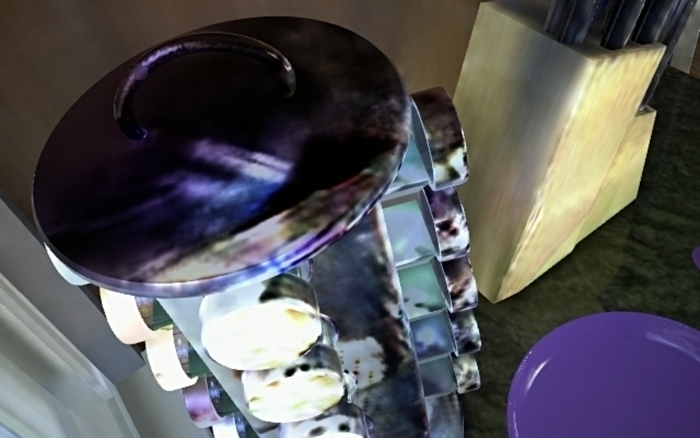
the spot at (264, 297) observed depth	24cm
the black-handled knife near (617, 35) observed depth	44cm
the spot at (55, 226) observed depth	25cm
